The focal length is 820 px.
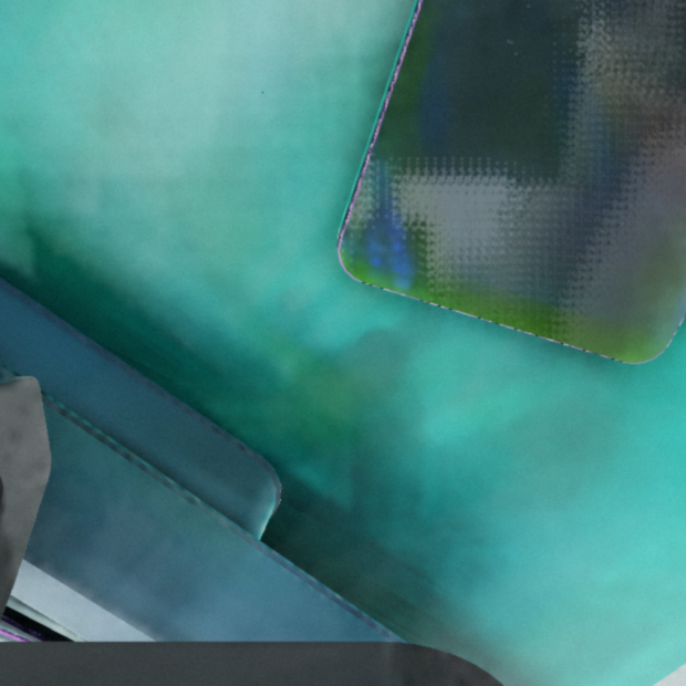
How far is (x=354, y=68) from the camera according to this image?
16.3 cm

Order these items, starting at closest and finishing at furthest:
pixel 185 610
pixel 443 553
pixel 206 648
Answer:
pixel 206 648 < pixel 185 610 < pixel 443 553

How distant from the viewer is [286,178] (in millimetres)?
174

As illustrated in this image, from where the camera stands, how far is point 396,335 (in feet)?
0.63

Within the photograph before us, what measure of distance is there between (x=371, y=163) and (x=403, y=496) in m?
0.09

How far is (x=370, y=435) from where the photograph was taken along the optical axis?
0.20 meters

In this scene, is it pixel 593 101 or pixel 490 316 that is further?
pixel 490 316

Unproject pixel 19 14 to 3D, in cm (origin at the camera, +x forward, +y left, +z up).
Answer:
(16.0, 6.4, 6.5)

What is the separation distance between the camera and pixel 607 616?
0.23 metres

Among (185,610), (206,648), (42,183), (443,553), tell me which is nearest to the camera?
(206,648)

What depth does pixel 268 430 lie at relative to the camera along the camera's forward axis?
8.09 inches

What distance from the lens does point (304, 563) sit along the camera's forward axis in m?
0.23

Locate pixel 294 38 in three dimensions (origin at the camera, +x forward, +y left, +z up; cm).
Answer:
(16.1, 1.0, 6.1)

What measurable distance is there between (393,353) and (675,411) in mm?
70

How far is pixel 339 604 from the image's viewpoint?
182mm

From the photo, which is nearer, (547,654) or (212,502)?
(212,502)

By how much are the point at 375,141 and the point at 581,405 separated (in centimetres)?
8.5

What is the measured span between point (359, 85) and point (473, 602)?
14.5 cm

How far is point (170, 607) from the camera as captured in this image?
0.15 metres

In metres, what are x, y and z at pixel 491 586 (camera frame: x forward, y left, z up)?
(0.227, -0.041, -0.067)

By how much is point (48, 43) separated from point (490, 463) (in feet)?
0.46

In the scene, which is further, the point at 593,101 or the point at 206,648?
the point at 593,101

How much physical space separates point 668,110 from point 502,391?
7.5cm
